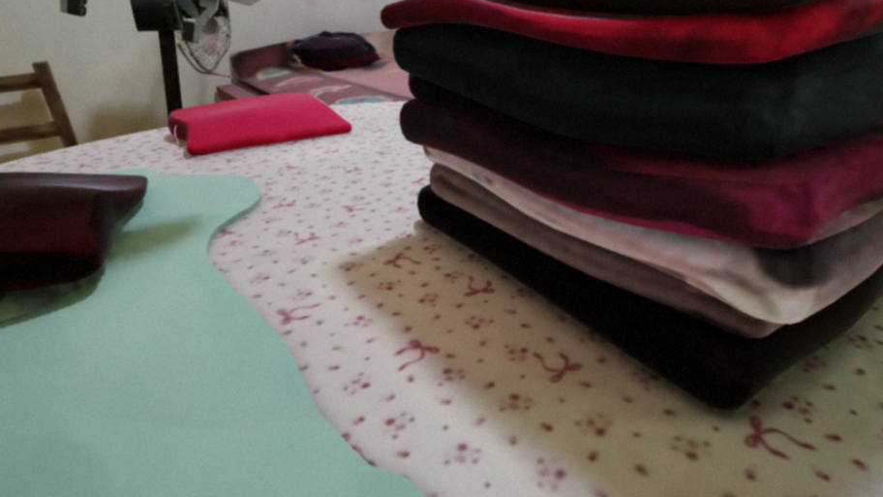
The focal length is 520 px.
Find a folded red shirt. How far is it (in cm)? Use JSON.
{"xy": [774, 38], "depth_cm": 20.9}
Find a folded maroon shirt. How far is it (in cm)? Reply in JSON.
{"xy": [72, 234], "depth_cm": 39.2}
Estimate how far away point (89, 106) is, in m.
1.77
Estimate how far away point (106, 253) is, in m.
0.41
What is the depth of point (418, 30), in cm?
40.1
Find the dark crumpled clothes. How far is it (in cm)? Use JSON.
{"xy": [326, 59], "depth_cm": 191.2}
